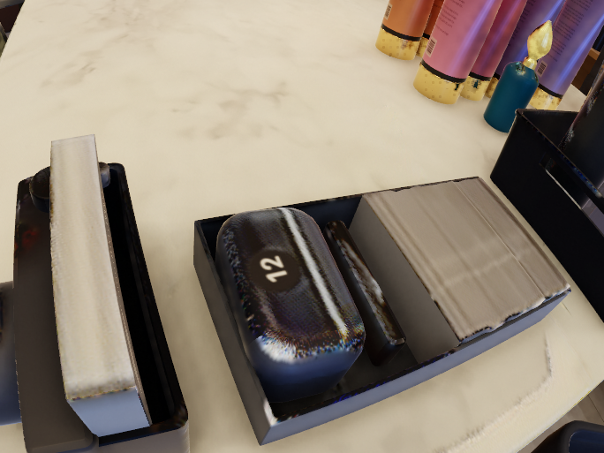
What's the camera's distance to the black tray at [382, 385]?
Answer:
5.7 inches.
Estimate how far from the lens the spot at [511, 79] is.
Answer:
13.2 inches.
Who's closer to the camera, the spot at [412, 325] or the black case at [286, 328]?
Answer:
The black case at [286, 328].
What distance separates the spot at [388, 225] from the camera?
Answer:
7.6 inches.
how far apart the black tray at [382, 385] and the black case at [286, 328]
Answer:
1.7 inches.
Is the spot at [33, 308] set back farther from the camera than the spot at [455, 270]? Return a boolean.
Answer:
False
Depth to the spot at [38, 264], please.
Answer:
4.5 inches.
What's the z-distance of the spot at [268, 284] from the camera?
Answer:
5.8 inches.
